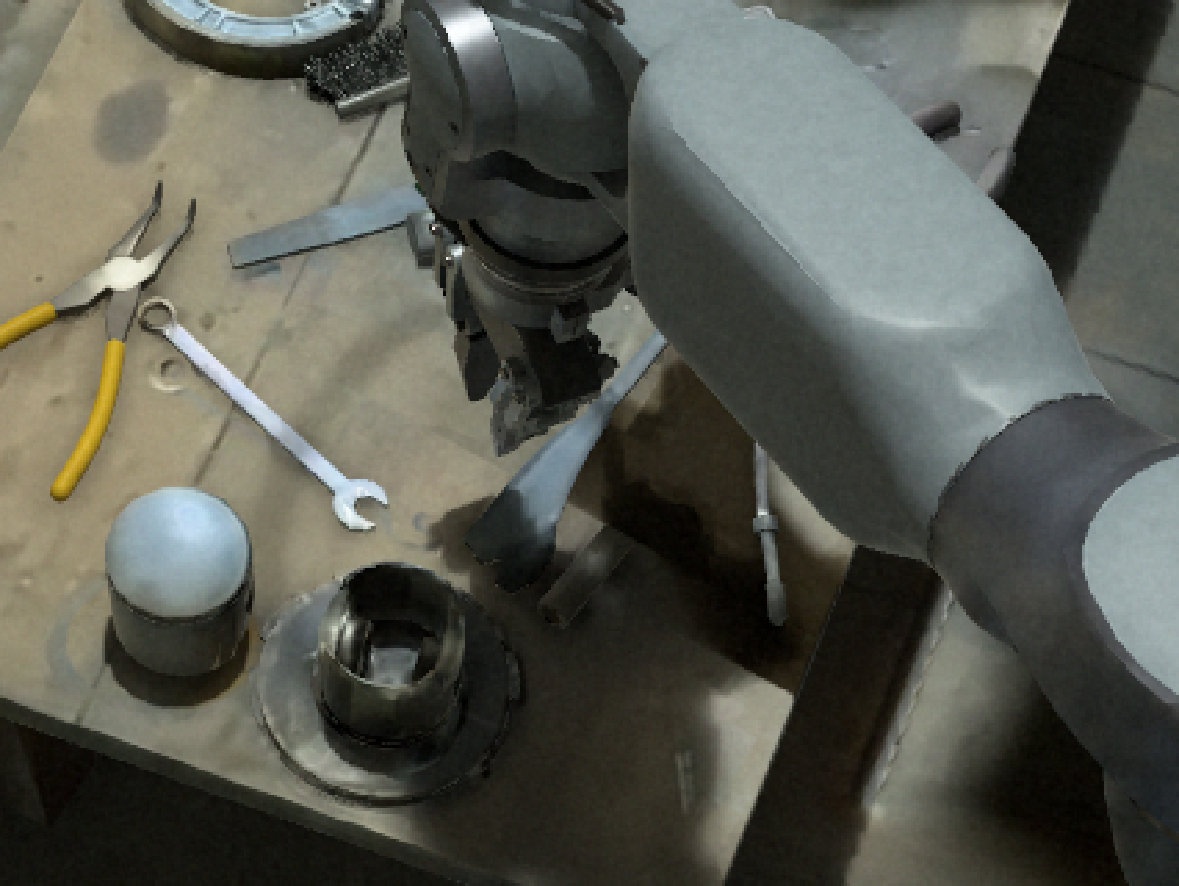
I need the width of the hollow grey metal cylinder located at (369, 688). Best guess: 0.06 m.
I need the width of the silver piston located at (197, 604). Best guess: 0.06 m.
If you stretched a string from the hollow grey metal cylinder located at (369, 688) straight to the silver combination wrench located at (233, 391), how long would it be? Estimated: 0.18 m.
